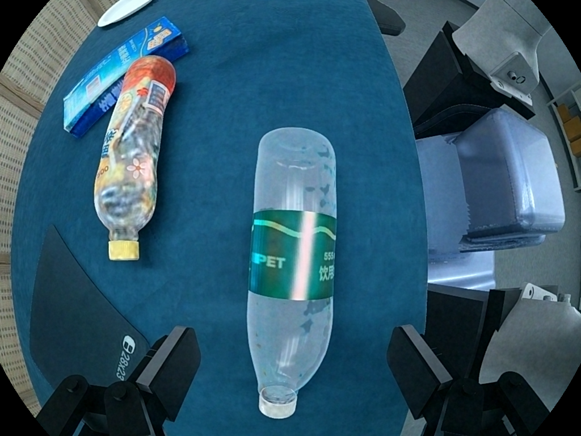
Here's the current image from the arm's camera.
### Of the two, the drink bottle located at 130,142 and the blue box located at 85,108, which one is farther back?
the blue box

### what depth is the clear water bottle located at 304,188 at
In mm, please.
about 141 mm

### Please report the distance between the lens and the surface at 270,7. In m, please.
about 0.258 m

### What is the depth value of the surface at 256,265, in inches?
about 5.6 in

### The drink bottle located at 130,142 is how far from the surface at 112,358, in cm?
about 24.4 cm

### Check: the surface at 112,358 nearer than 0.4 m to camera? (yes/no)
yes

